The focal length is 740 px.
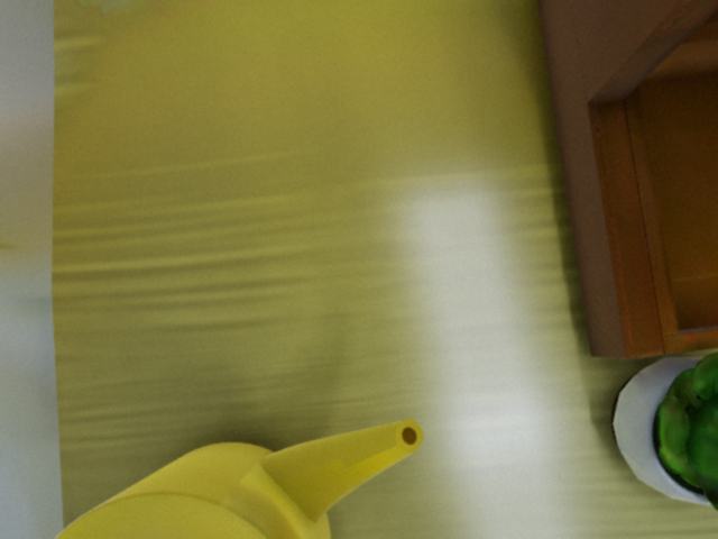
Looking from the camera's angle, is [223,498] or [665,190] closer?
[223,498]

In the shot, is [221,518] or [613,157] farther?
[613,157]

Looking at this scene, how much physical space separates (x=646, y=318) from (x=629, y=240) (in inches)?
1.25

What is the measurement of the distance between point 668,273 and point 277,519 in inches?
7.04

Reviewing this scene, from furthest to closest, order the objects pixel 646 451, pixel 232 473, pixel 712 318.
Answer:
pixel 712 318, pixel 646 451, pixel 232 473

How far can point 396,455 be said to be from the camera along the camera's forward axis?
242mm

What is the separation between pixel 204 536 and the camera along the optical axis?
8.72 inches

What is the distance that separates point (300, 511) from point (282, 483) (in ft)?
0.041

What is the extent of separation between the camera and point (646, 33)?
0.236 meters

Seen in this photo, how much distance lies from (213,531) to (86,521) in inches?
1.53

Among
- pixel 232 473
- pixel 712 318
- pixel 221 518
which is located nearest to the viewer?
pixel 221 518

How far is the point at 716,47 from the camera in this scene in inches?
12.35

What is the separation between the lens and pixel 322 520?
0.313 meters

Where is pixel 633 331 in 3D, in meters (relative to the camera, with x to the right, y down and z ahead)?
(0.109, 0.025, 0.293)

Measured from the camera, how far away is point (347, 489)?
26.7cm

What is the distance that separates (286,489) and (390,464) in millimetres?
53

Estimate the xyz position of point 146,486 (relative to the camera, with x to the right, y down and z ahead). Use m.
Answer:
(-0.068, 0.070, 0.236)

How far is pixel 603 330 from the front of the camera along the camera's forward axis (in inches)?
12.52

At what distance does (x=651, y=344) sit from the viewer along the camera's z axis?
29.3 centimetres

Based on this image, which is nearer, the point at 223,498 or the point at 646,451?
the point at 223,498

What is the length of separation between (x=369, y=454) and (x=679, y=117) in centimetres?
21.8

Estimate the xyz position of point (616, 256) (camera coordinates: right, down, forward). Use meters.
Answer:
(0.104, -0.005, 0.296)

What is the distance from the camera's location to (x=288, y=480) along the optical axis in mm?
280
